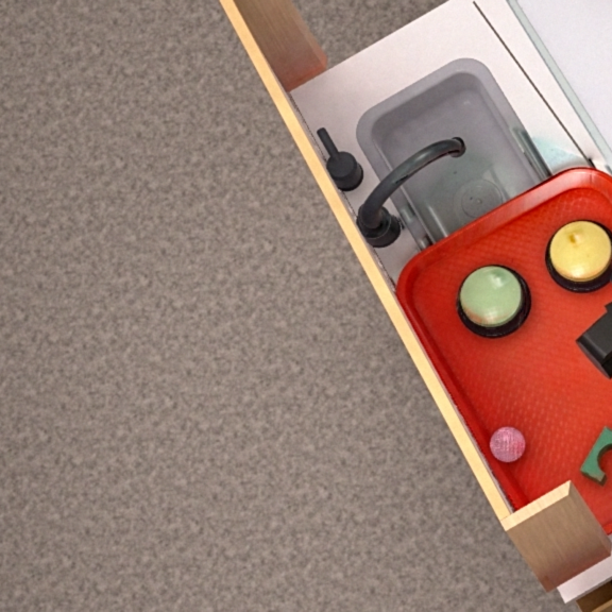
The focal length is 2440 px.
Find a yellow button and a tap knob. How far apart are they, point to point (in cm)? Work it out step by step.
Yellow button: pixel (572, 262), depth ≈ 285.6 cm
Tap knob: pixel (337, 167), depth ≈ 293.0 cm
Offset across the image ≈ 30.3 cm
Depth offset = 293.0 - 285.6 = 7.4 cm
Straight-line distance = sqrt(offset across the image^2 + depth offset^2) = sqrt(30.3^2 + 7.4^2) = 31.2 cm
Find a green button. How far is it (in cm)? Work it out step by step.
Pixel: (496, 299)
Edge pixels: (455, 301), (531, 301)
Size in pixels = 531 - 455 = 76 px
Real size ≈ 9.0 cm
Depth = focal length * real size / size in pixels = 2440 * 9.0 / 76 = 288.9 cm
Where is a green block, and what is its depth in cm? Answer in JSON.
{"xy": [609, 438], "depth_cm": 280.0}
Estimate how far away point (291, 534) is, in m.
3.621
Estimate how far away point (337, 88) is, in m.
3.006
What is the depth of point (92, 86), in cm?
386.8
